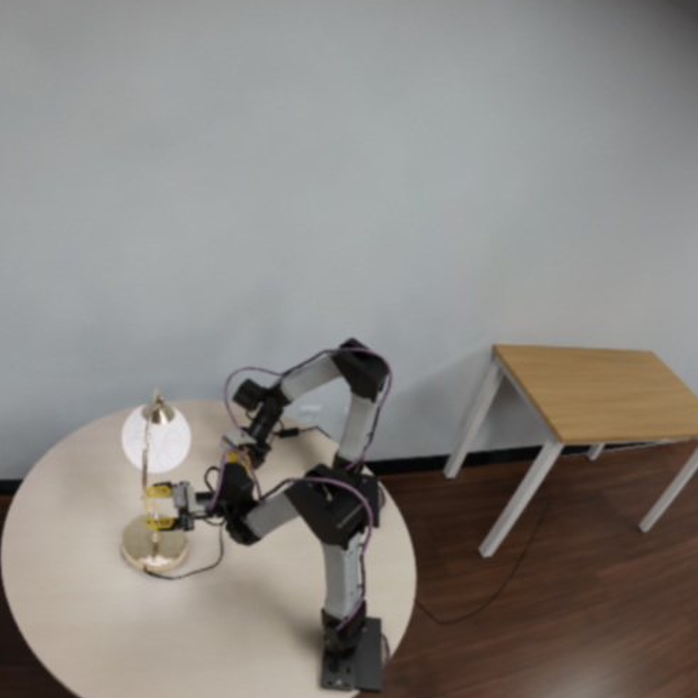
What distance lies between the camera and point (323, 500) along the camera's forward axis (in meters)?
0.89

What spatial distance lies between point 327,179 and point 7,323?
1.13m

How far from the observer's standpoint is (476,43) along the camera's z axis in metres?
1.59

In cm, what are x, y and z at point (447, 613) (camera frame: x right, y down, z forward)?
(41.3, 105.4, 207.1)

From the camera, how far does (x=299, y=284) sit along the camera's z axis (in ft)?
6.26

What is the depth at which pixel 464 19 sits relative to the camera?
1529 millimetres

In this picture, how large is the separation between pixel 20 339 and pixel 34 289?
20.0 cm

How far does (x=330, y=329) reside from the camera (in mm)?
2062

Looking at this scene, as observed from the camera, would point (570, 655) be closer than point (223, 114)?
No

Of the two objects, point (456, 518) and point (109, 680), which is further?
point (456, 518)

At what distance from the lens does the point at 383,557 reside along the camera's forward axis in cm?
131.8

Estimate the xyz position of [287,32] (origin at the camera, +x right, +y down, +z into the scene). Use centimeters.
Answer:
(-15.6, -89.3, 140.4)

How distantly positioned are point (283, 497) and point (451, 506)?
1831mm

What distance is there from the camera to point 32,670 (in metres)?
1.42

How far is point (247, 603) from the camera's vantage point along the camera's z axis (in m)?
1.12

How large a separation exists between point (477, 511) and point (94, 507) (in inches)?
75.21

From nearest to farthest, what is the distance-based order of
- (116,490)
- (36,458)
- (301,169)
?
(116,490), (301,169), (36,458)
